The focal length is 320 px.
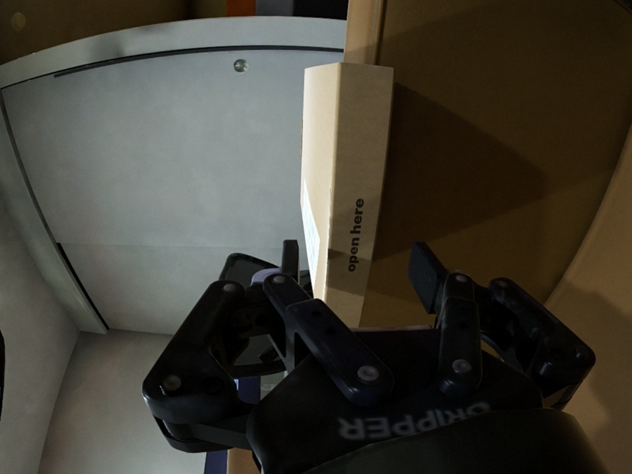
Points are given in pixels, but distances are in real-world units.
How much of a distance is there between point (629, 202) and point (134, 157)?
1.822 m

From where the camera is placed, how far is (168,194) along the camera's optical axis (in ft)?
5.382

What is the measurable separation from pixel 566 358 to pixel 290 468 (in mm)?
88

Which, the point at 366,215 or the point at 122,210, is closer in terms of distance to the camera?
the point at 366,215

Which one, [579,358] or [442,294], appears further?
[442,294]

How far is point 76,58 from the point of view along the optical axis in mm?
1057

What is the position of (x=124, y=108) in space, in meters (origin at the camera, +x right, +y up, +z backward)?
(-0.932, 0.628, -1.296)

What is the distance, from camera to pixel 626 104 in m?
0.169

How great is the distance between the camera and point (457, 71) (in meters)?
0.166

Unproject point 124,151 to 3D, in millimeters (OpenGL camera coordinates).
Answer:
(-1001, 448, -1444)

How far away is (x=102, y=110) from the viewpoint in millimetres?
1281

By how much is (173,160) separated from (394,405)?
1685mm

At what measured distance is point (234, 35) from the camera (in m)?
1.127

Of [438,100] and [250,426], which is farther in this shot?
[438,100]

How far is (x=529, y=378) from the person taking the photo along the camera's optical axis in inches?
2.94

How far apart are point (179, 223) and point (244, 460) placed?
1583 mm

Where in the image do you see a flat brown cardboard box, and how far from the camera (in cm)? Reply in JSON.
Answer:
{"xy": [356, 149], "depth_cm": 14.0}

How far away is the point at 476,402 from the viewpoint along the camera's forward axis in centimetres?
6.9
